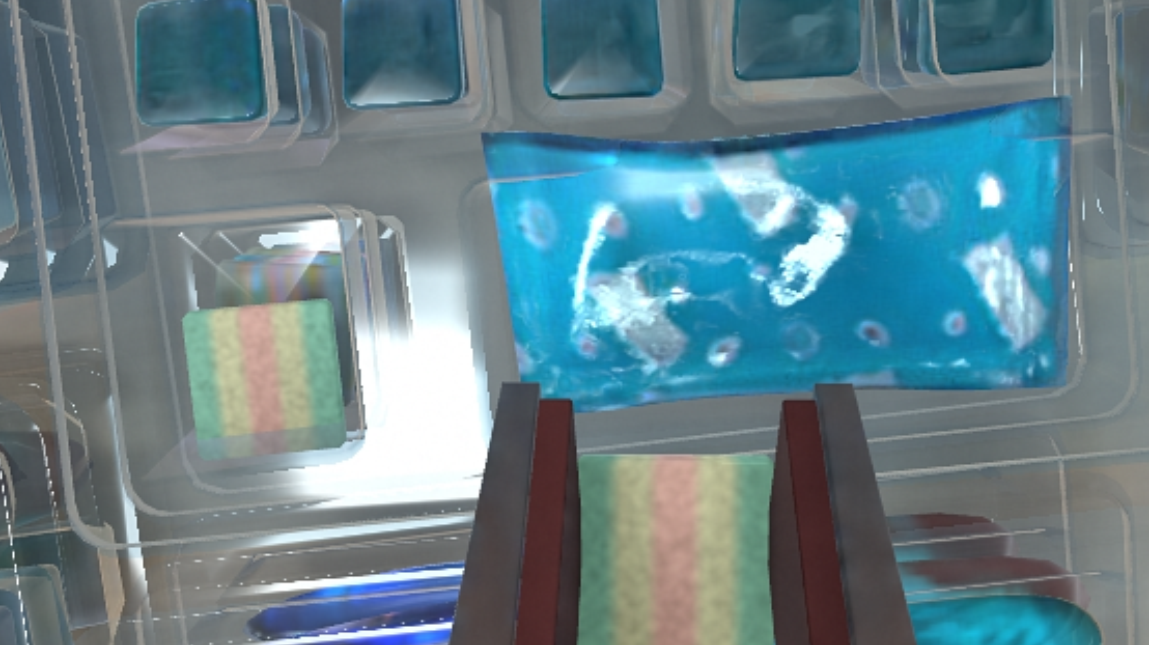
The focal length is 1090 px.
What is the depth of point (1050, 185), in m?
0.146
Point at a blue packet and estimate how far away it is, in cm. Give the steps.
Position in the image: (809, 276)
Edge pixels: (504, 274), (1067, 243)
Size in pixels = sqrt((1067 - 504)^2 + (274 - 243)^2) = 564 px
Physical size ≈ 7.7 cm
Depth = focal length * physical size / size in pixels = 1090 * 7.7 / 564 = 14.9 cm
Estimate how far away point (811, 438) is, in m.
0.095
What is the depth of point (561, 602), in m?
0.086
